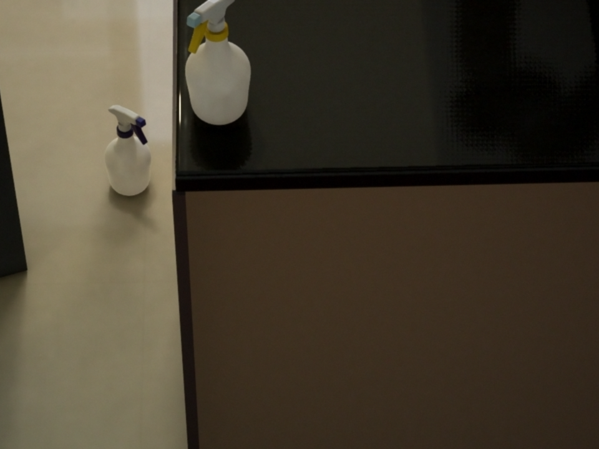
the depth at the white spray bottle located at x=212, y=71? Estimated at 8.7 feet.
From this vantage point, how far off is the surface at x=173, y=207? Its depth is about 8.9 feet.
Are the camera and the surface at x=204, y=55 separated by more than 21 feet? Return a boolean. false
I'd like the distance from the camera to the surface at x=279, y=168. Maybe 8.8 feet.
